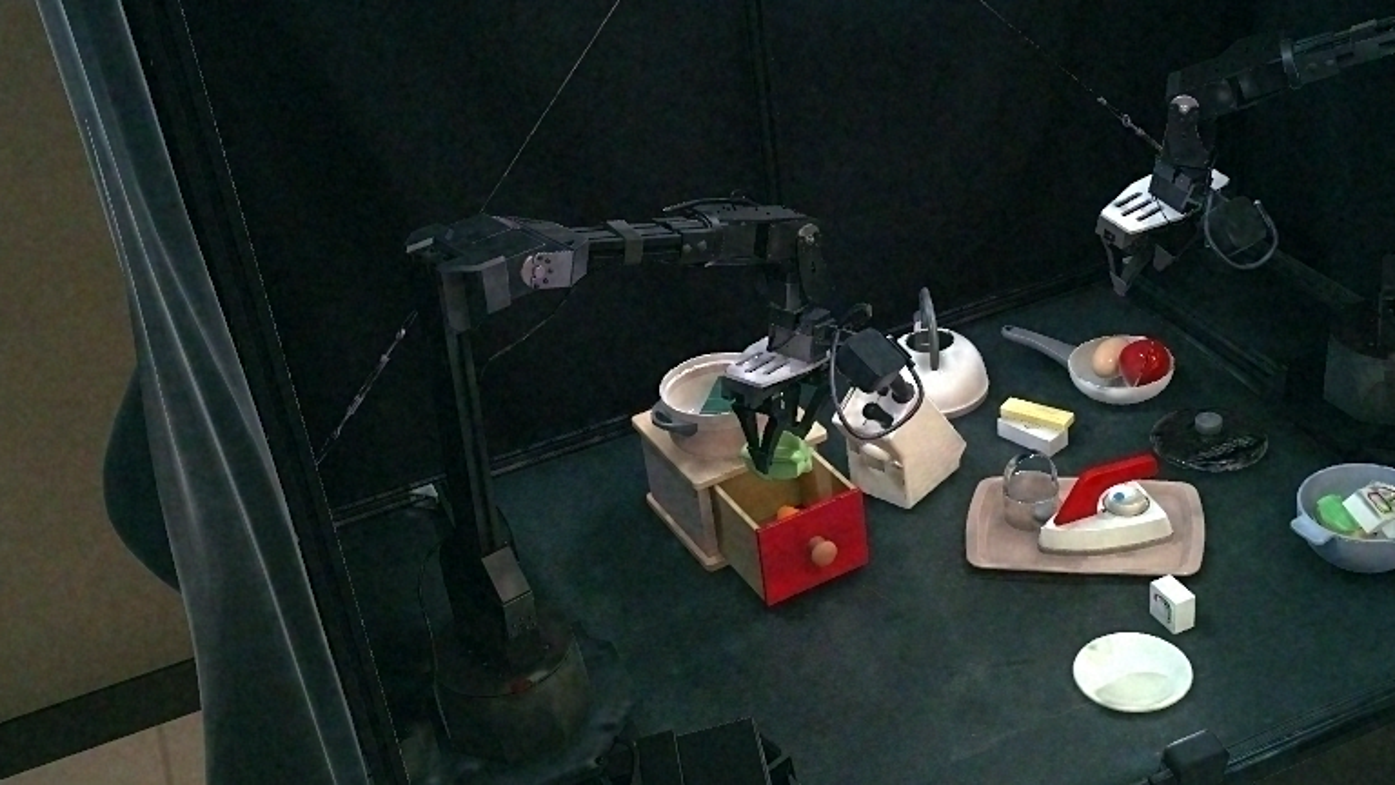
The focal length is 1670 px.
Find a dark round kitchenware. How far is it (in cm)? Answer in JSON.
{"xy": [1236, 438], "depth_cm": 171.2}
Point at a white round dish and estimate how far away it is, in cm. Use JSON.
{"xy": [1130, 665], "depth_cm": 146.4}
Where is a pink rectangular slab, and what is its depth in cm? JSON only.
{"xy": [1188, 549], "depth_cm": 157.9}
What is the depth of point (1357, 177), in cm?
188.0
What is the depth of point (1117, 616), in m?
1.525
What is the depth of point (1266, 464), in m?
1.692
